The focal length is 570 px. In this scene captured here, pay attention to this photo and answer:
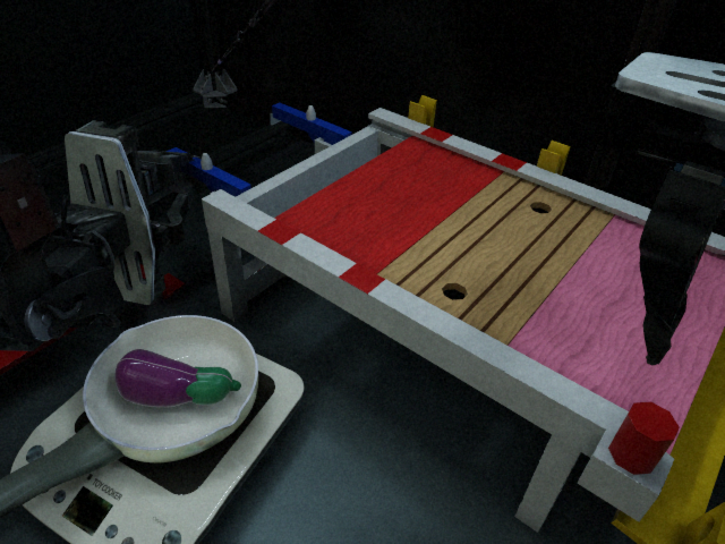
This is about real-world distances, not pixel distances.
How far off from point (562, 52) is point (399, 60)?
198mm

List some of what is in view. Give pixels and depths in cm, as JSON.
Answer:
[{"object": "rectangular panel", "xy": [408, 209], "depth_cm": 47.1}, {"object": "bracket", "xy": [335, 136], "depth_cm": 58.6}, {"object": "table", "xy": [380, 304], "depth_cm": 37.5}, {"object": "pin", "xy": [645, 419], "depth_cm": 27.4}, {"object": "toy eggplant", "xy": [212, 387], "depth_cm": 40.0}]

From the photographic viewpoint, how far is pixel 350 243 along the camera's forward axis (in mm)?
432

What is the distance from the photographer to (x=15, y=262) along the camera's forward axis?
33.0 centimetres

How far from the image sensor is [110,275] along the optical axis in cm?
39.6

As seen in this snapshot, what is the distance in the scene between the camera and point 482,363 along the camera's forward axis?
0.34 m

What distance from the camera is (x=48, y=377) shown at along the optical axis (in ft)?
1.56

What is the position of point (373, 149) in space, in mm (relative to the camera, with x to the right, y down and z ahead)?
(11, -130, 600)

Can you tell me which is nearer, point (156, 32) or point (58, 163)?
point (58, 163)

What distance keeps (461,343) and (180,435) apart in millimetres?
207

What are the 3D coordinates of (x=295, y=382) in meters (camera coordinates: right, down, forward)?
(-0.053, 0.086, 0.441)

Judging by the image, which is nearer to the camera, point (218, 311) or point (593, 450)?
point (593, 450)

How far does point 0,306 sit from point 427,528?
301mm

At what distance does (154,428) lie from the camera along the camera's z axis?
1.313ft

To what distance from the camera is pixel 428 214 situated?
0.47 metres

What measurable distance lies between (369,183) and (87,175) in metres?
0.42

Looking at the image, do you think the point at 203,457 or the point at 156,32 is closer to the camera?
the point at 203,457

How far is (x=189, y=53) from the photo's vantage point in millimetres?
849
